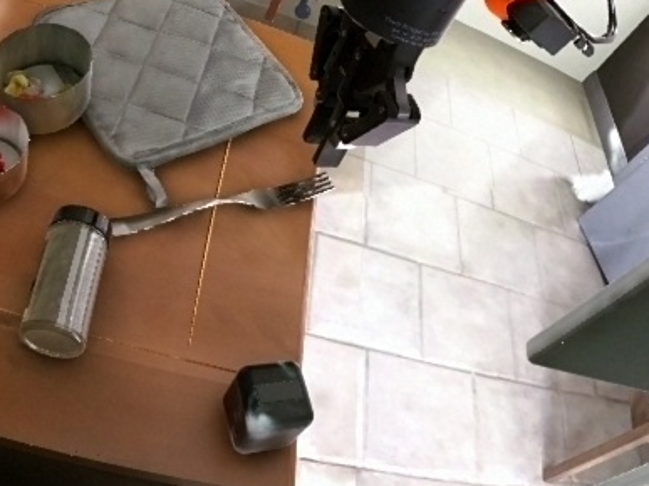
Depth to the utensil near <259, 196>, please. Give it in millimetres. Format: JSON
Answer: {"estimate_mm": 513}
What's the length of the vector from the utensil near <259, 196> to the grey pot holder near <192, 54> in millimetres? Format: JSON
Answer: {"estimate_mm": 165}
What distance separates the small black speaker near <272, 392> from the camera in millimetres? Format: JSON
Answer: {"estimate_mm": 366}
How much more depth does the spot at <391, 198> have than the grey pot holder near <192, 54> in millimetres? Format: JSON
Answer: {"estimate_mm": 1301}
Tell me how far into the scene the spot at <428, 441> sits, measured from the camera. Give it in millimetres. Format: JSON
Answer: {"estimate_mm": 1449}
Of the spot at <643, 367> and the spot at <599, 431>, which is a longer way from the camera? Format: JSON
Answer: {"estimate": "spot at <599, 431>"}
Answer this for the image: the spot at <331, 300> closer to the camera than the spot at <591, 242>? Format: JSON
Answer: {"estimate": true}
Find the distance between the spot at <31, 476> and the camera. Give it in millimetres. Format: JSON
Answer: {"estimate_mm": 453}
